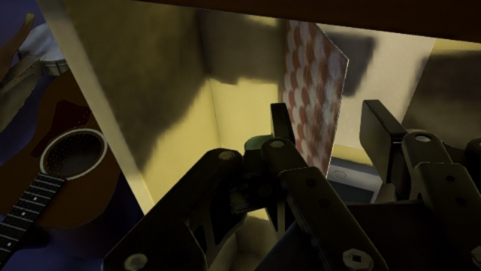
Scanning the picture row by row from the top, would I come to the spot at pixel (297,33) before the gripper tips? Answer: Yep.
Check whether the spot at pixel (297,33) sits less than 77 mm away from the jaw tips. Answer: Yep.
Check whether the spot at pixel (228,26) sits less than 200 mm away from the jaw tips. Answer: Yep.
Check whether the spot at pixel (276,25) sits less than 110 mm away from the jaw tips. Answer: Yep.
